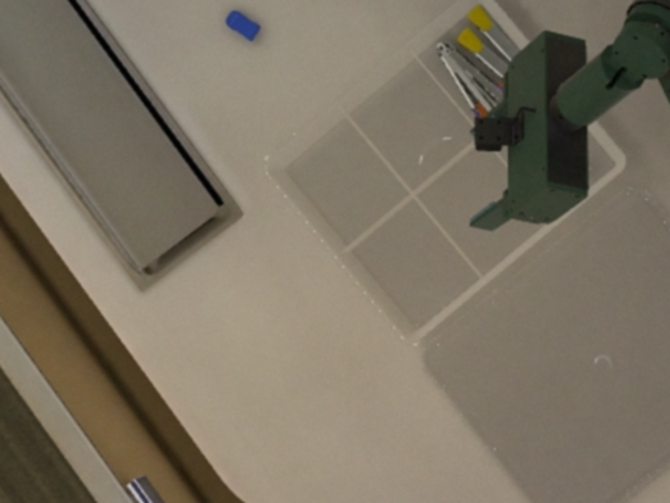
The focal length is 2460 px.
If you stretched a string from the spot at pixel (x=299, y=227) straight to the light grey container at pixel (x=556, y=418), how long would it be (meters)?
0.34m

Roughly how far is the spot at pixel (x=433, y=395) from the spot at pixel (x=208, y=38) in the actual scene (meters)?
0.45m

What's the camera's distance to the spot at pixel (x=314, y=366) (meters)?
2.61m

